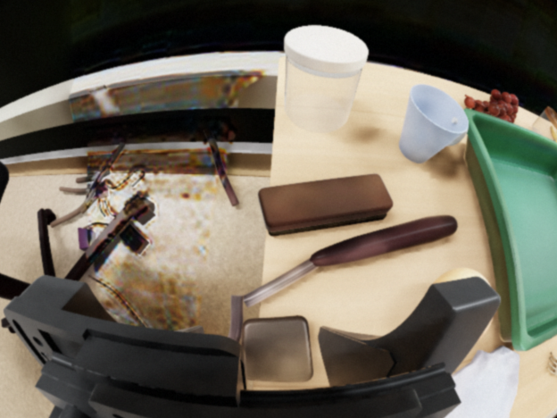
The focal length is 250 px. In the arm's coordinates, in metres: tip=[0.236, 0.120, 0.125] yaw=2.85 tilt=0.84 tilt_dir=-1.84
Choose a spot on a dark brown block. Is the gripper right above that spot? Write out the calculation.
Dark brown block: at (295, 199)
Going straight down, the gripper lands at: (263, 331)
Error right in the image ≈ 0.029 m
Error up in the image ≈ 0.108 m
Image right, in the arm's axes = (cos(yaw), sin(yaw)) = (cos(2.85), sin(2.85)) = (-0.958, 0.287)
Image up, in the arm's axes = (-sin(yaw), cos(yaw)) = (-0.287, -0.958)
Move = error right · image right + error up · image up = 0.029 · (-0.958, 0.287) + 0.108 · (-0.287, -0.958) = (-0.059, -0.095) m
Goal = tip + move = (0.236, 0.120) + (-0.059, -0.095) = (0.177, 0.025) m
Length of the move = √((-0.059)² + (-0.095)²) = 0.112 m
Lined up (within 0.02 m)? 0.112 ≥ 0.02, so no
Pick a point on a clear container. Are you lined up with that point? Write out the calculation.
Clear container: at (322, 99)
Going straight down, the gripper lands at: (263, 331)
Error right in the image ≈ 0.062 m
Error up in the image ≈ 0.205 m
Image right, in the arm's axes = (cos(yaw), sin(yaw)) = (cos(2.85), sin(2.85)) = (-0.958, 0.287)
Image up, in the arm's axes = (-sin(yaw), cos(yaw)) = (-0.287, -0.958)
Move = error right · image right + error up · image up = 0.062 · (-0.958, 0.287) + 0.205 · (-0.287, -0.958) = (-0.118, -0.179) m
Goal = tip + move = (0.236, 0.120) + (-0.118, -0.179) = (0.118, -0.059) m
Length of the move = √((-0.118)² + (-0.179)²) = 0.214 m
Lined up (within 0.02 m)? 0.214 ≥ 0.02, so no
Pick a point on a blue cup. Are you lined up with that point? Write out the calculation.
Blue cup: at (430, 129)
Going straight down, the gripper lands at: (263, 331)
Error right in the image ≈ 0.165 m
Error up in the image ≈ 0.162 m
Image right, in the arm's axes = (cos(yaw), sin(yaw)) = (cos(2.85), sin(2.85)) = (-0.958, 0.287)
Image up, in the arm's axes = (-sin(yaw), cos(yaw)) = (-0.287, -0.958)
Move = error right · image right + error up · image up = 0.165 · (-0.958, 0.287) + 0.162 · (-0.287, -0.958) = (-0.205, -0.108) m
Goal = tip + move = (0.236, 0.120) + (-0.205, -0.108) = (0.031, 0.012) m
Length of the move = √((-0.205)² + (-0.108)²) = 0.232 m
Lined up (within 0.02 m)? 0.232 ≥ 0.02, so no
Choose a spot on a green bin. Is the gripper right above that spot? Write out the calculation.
Green bin: at (510, 187)
Going straight down, the gripper lands at: (263, 331)
Error right in the image ≈ 0.358 m
Error up in the image ≈ 0.140 m
Image right, in the arm's axes = (cos(yaw), sin(yaw)) = (cos(2.85), sin(2.85)) = (-0.958, 0.287)
Image up, in the arm's axes = (-sin(yaw), cos(yaw)) = (-0.287, -0.958)
Move = error right · image right + error up · image up = 0.358 · (-0.958, 0.287) + 0.140 · (-0.287, -0.958) = (-0.383, -0.031) m
Goal = tip + move = (0.236, 0.120) + (-0.383, -0.031) = (-0.147, 0.089) m
Length of the move = √((-0.383)² + (-0.031)²) = 0.384 m
Lined up (within 0.02 m)? 0.384 ≥ 0.02, so no
